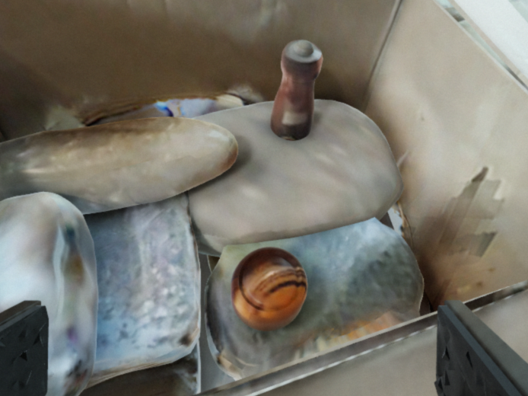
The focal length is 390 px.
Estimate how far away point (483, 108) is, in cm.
34.7
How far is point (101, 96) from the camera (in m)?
0.41
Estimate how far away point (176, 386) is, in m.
0.33
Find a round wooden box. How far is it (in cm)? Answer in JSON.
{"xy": [275, 285], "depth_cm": 32.9}
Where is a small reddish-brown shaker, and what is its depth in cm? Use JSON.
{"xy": [287, 119], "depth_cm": 41.8}
